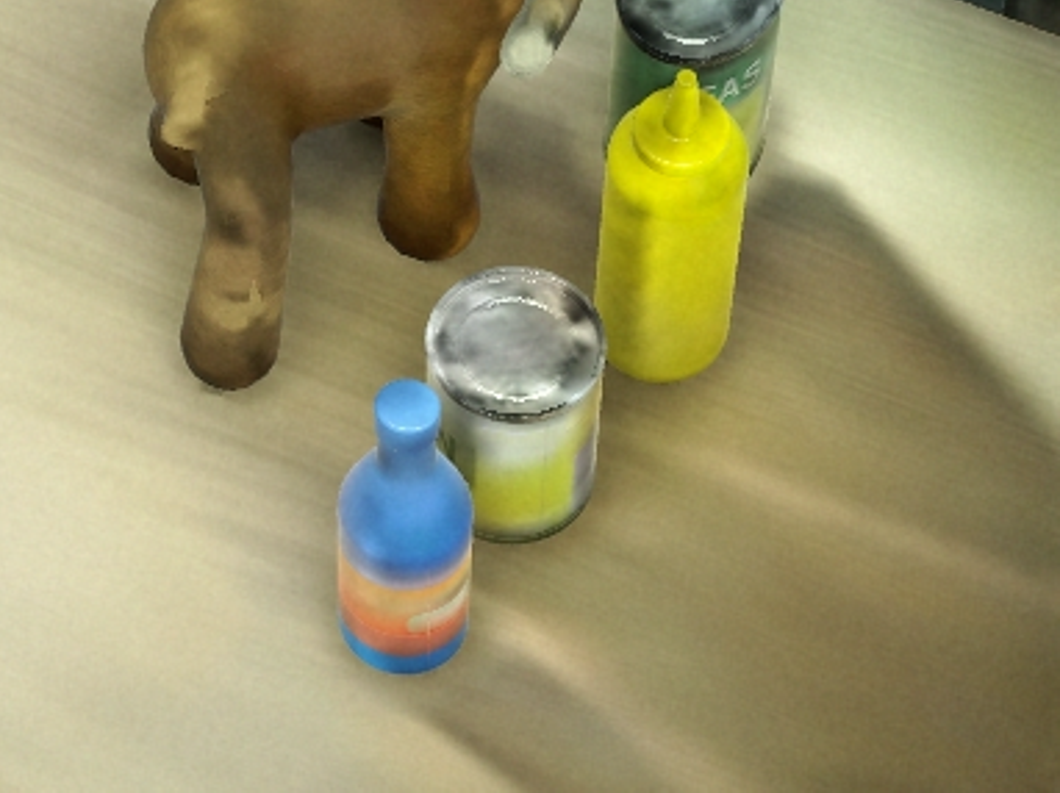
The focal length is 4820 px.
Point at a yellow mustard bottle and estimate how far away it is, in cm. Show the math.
Position in the image: (672, 173)
Edge pixels: (602, 220), (740, 231)
Apparent size = sqrt((740 - 602)^2 + (231 - 220)^2) = 138 px
Real size: about 3.5 cm
Distance = focal length * real size / apparent size = 4820 * 3.5 / 138 = 122.2 cm
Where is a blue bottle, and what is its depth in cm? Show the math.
Position in the image: (423, 625)
Edge pixels: (338, 526), (471, 526)
Apparent size = 471 - 338 = 133 px
Real size: about 3.3 cm
Distance = focal length * real size / apparent size = 4820 * 3.3 / 133 = 119.6 cm
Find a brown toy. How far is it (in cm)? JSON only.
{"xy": [306, 40], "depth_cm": 123.7}
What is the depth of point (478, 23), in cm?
123.8
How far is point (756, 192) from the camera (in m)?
1.31
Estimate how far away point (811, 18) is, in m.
1.34
